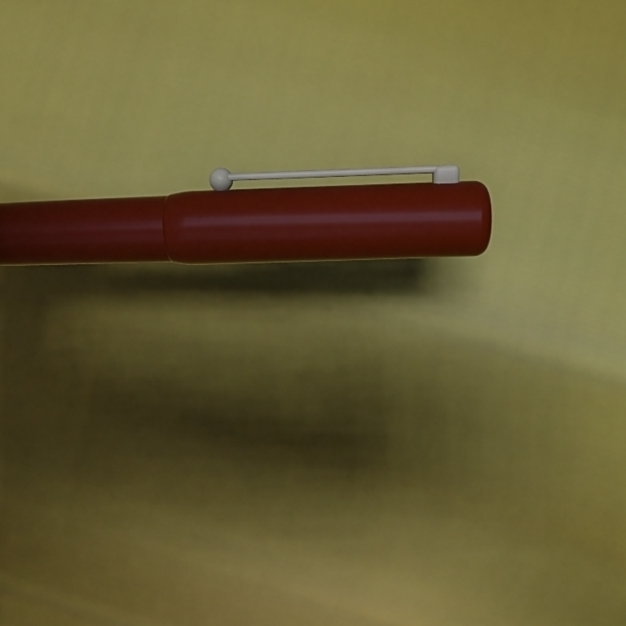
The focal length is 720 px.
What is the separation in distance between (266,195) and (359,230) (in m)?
0.019

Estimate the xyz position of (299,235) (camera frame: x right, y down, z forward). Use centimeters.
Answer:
(-0.3, -1.5, 13.5)

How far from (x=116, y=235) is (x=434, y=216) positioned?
60 mm

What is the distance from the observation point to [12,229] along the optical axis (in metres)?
0.139

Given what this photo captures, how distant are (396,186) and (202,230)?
38 millimetres

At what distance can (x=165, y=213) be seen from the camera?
0.449 feet

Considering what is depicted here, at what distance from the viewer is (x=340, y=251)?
13.7 cm

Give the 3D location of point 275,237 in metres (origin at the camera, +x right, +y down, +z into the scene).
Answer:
(-0.007, -0.014, 0.135)

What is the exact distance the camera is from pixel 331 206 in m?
0.135

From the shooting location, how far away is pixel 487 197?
134mm

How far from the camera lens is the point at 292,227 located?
135 mm

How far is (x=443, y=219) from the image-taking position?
13.3 centimetres

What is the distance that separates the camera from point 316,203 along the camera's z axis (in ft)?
0.443

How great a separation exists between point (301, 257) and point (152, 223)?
0.095 ft

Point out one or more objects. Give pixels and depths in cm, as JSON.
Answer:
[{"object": "dark red fountain pen", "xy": [33, 238], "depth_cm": 13.9}]
